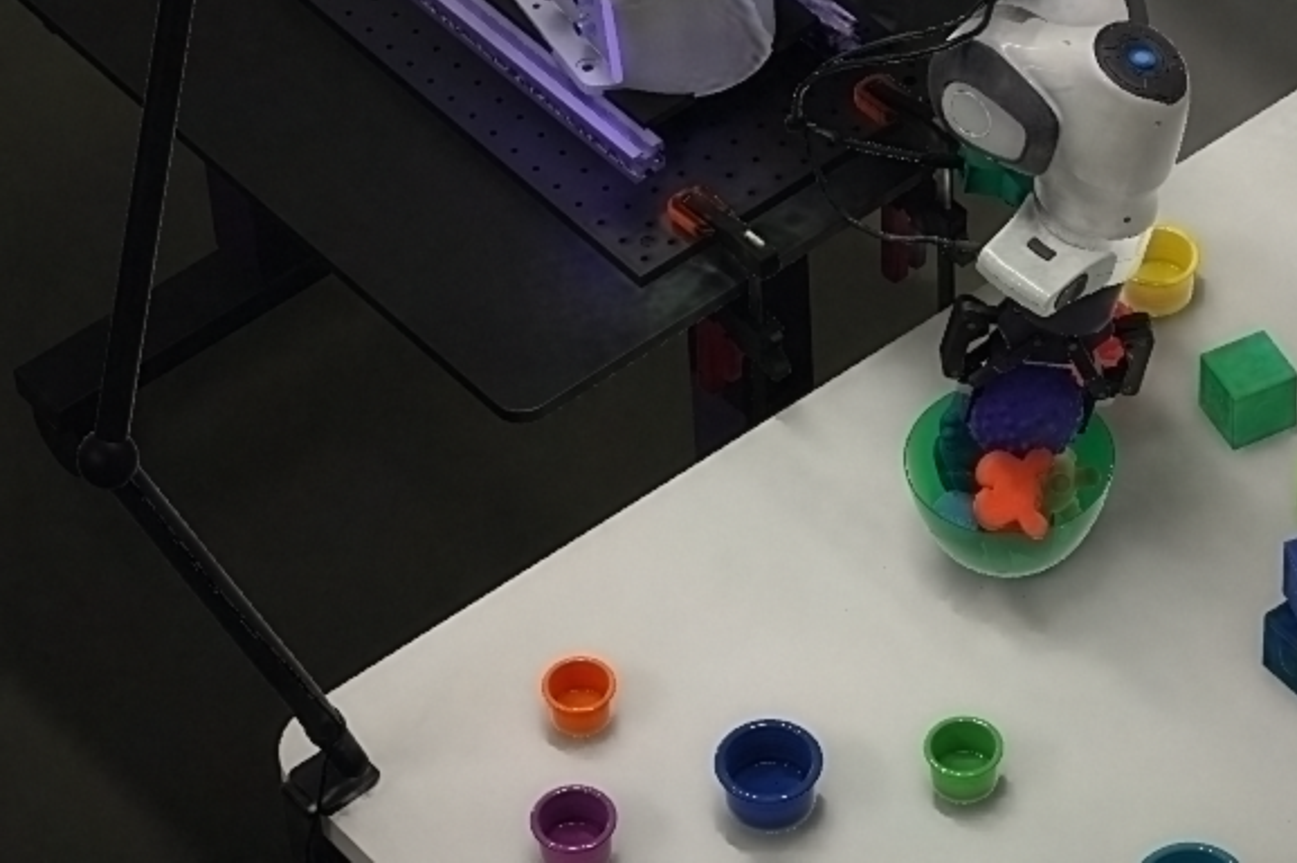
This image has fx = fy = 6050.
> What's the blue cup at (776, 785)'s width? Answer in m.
That'd be about 0.07m.
